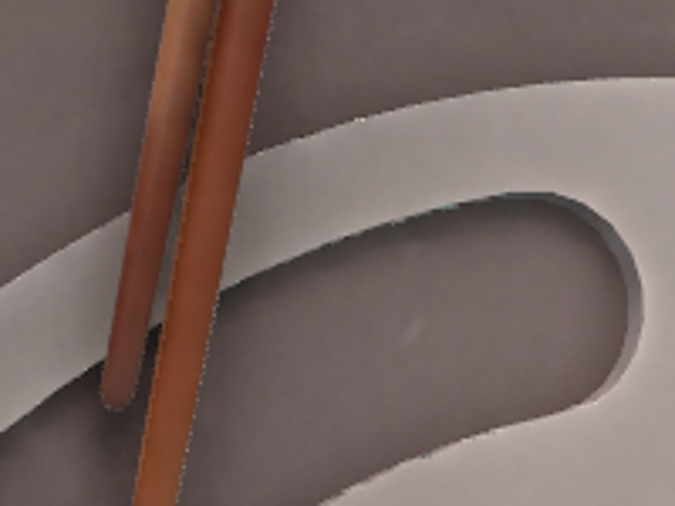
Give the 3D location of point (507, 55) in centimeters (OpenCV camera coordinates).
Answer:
(2.3, -2.7, 21.0)

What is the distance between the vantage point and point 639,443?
0.660 ft

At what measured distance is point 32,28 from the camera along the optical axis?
0.188m

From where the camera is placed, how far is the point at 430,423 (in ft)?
0.645

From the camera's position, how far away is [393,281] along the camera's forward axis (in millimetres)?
198

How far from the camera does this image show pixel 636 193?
0.680 feet

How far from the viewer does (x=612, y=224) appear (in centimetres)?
20.5

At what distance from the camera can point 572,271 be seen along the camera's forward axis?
20.7 centimetres

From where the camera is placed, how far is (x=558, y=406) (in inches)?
7.99

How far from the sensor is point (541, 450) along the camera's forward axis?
0.197 meters
